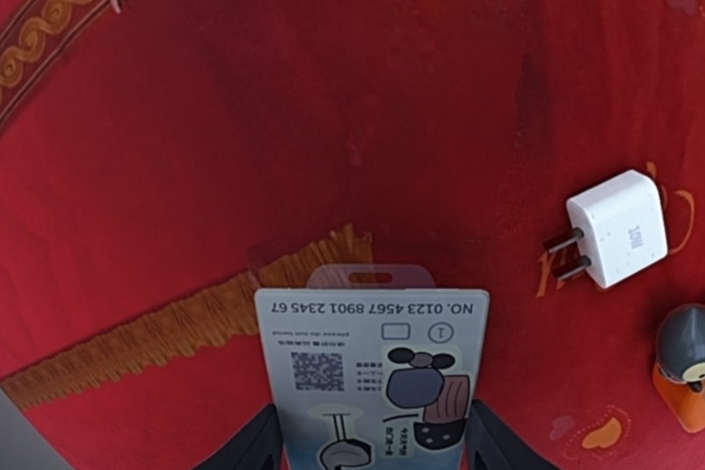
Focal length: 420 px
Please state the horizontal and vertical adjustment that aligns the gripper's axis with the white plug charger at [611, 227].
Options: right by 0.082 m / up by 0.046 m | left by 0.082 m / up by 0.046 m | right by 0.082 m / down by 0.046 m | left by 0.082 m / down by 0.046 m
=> right by 0.082 m / up by 0.046 m
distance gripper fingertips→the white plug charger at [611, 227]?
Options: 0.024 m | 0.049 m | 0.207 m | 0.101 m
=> 0.101 m
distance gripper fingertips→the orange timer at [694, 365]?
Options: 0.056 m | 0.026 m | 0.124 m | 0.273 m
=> 0.124 m
